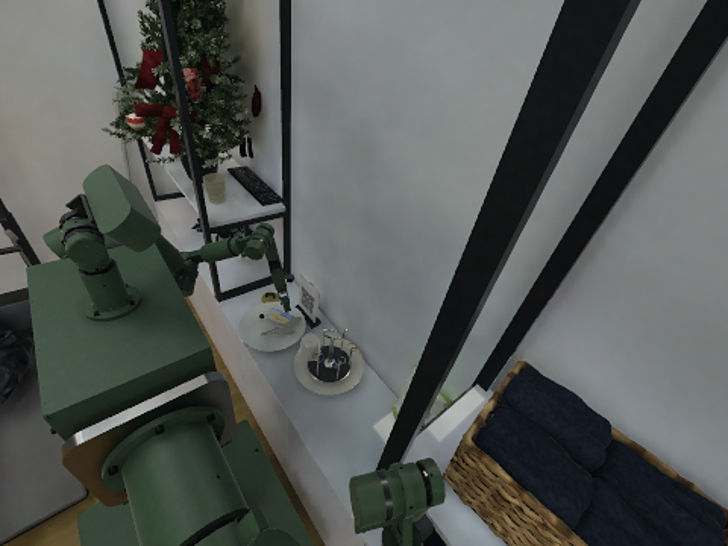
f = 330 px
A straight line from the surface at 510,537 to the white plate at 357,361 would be 807 mm long.
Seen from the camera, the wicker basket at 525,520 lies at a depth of 529 mm.
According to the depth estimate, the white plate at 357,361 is 1332 mm from the camera.
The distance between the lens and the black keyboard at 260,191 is 1492 mm.
